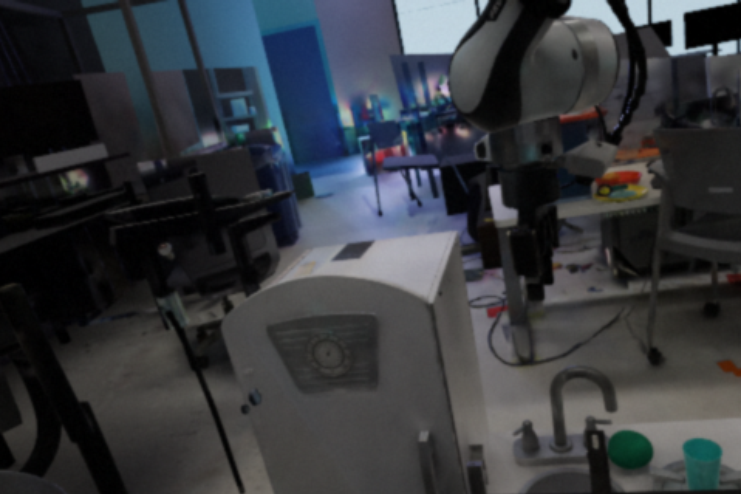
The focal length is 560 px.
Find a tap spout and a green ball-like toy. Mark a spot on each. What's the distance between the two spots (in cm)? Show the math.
Tap spout: pixel (607, 395), depth: about 85.6 cm
Green ball-like toy: pixel (638, 446), depth: about 83.9 cm
Gap in the image plane: about 8.3 cm
Depth gap = 85.6 - 83.9 = 1.7 cm
Straight-line distance = sqrt(gap in the image plane^2 + depth gap^2) = sqrt(8.3^2 + 1.7^2) = 8.5 cm
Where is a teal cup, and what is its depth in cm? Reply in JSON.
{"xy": [703, 477], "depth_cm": 76.1}
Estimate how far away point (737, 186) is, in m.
1.587
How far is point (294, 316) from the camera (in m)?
0.650
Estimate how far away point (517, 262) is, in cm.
69.1
